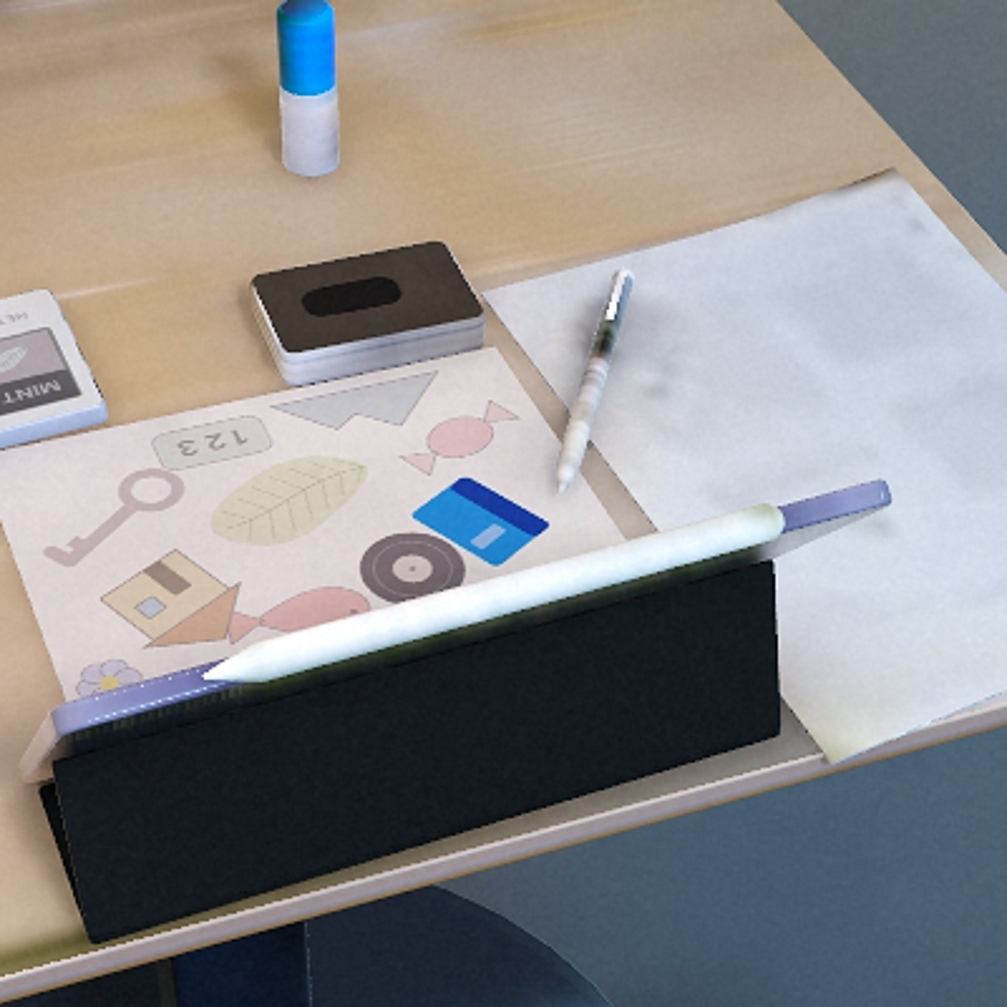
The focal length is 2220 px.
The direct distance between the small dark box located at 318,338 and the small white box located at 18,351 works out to 124 millimetres.
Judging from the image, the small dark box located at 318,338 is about 90 millimetres long.
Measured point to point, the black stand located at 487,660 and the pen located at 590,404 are 201 millimetres apart.
